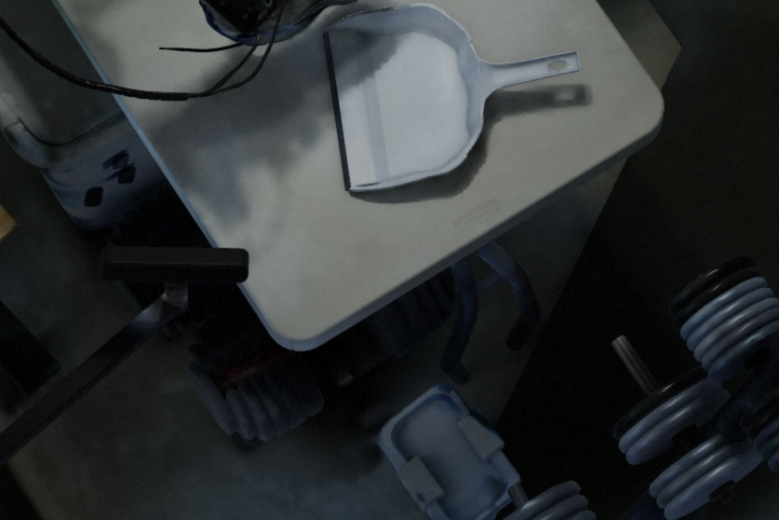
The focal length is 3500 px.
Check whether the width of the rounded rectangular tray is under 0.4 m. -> Yes.
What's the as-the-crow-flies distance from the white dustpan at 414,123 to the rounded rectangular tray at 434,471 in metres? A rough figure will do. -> About 0.7 m.
